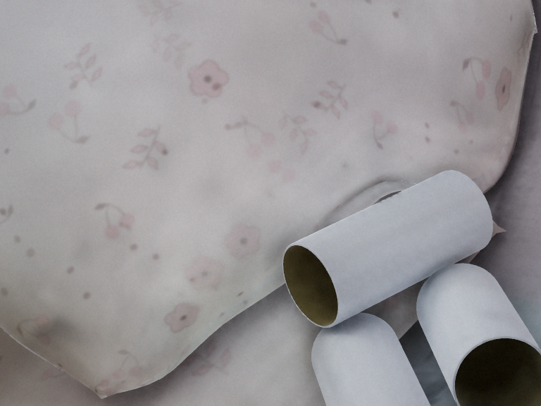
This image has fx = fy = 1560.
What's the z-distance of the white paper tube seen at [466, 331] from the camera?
Measured from the camera, the white paper tube seen at [466, 331] is 27.2 inches away.

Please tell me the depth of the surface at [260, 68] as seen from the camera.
From the lens, the surface at [260, 68] is about 30.6 inches away.

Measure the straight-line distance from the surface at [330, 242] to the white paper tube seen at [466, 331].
The distance separating the surface at [330, 242] and the white paper tube seen at [466, 331] is roughly 3.3 inches.

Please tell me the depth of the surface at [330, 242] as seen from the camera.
The camera is separated from the surface at [330, 242] by 29.0 inches.

